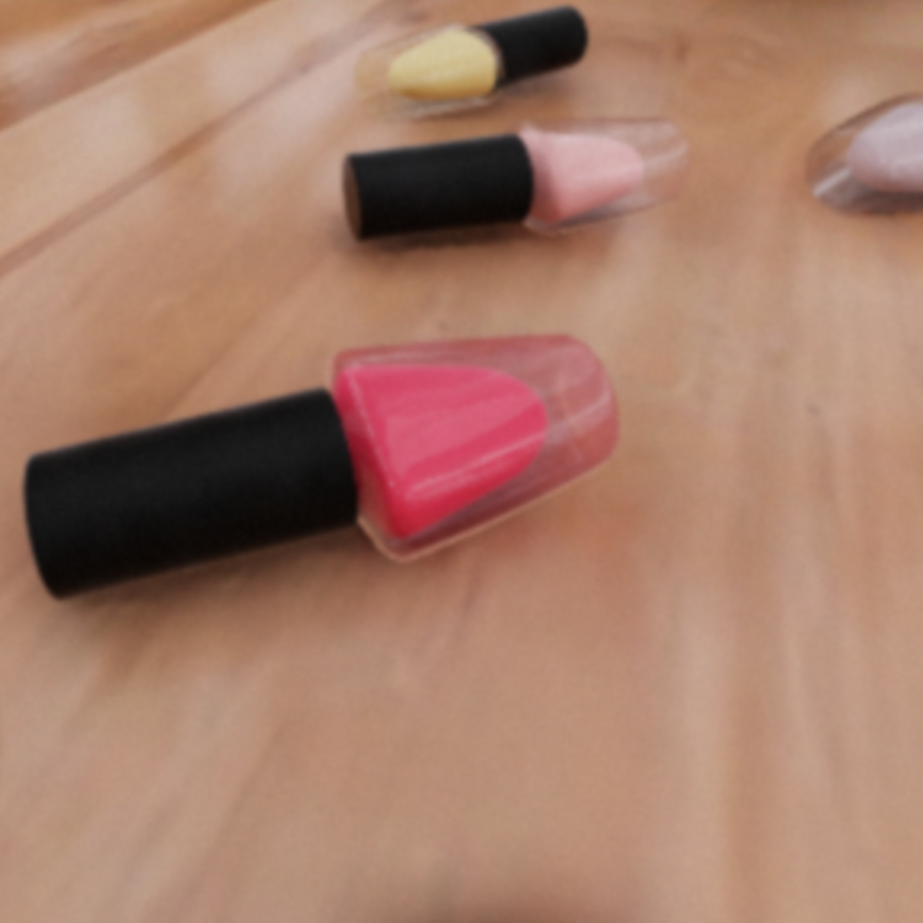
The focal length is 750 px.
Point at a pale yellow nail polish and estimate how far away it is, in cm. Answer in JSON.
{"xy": [397, 87], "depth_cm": 16.5}
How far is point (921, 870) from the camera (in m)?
0.06
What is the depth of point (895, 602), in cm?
8.0
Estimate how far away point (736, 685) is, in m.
0.07
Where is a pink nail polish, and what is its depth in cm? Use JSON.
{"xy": [423, 458], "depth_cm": 7.4}
